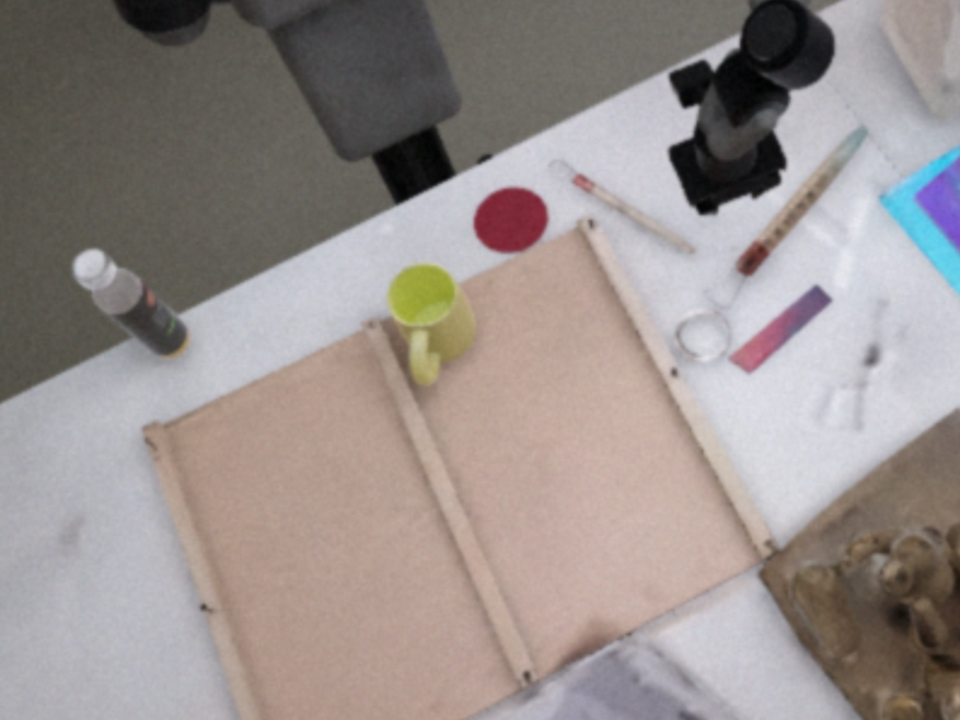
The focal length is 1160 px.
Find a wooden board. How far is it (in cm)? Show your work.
Position in the image: (438, 506)
Edges: (208, 625), (681, 374)
Size in pixels = √((681 − 208)² + (625 − 374)²) = 535 px
True size ≈ 56.4 cm
Depth = focal length × true size / size in pixels = 1160 × 56.4 / 535 = 122.3 cm
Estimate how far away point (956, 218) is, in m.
1.30
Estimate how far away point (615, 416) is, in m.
1.26
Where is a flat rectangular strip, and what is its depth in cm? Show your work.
Position in the image: (801, 317)
Edges: (738, 366), (825, 292)
Size in pixels = √((825 − 738)² + (366 − 292)²) = 114 px
True size ≈ 13.1 cm
Depth = focal length × true size / size in pixels = 1160 × 13.1 / 114 = 133.3 cm
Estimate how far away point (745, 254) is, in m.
1.30
